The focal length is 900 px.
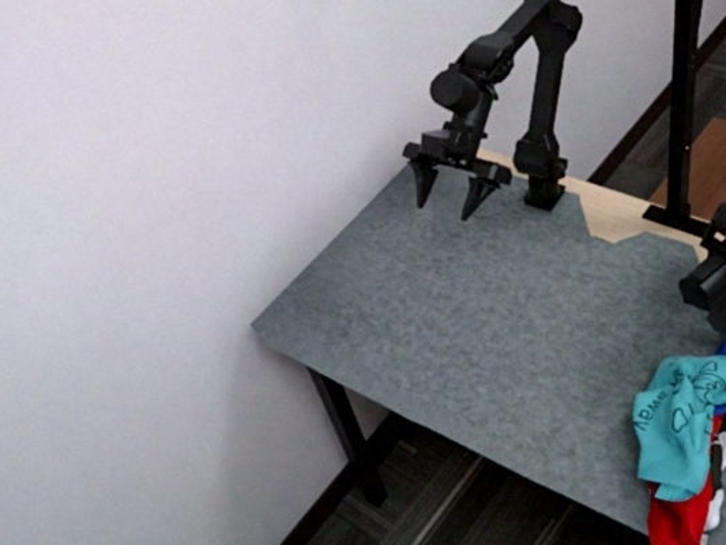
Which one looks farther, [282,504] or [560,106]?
[560,106]

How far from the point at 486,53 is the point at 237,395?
87.0 centimetres

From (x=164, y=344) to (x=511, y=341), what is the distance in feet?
2.05

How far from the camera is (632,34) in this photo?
2651 millimetres

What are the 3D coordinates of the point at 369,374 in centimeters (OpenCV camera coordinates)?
(1.2, 18.2, 160.8)

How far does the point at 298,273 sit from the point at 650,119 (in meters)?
1.64

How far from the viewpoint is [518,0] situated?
2.11 metres

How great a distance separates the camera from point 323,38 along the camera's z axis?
165.2 centimetres

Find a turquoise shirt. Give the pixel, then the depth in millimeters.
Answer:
(669,417), 1304 millimeters

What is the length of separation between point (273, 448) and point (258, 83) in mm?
849

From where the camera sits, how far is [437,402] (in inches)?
60.46

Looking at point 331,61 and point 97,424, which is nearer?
point 97,424

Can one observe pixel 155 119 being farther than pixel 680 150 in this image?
No

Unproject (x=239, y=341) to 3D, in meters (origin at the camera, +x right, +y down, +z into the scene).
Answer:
(-0.246, 0.137, 1.784)

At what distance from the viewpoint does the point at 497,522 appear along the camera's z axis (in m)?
2.18

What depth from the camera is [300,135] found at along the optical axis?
170.1 centimetres

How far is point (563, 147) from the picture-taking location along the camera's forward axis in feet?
8.44

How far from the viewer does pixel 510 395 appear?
4.963 ft
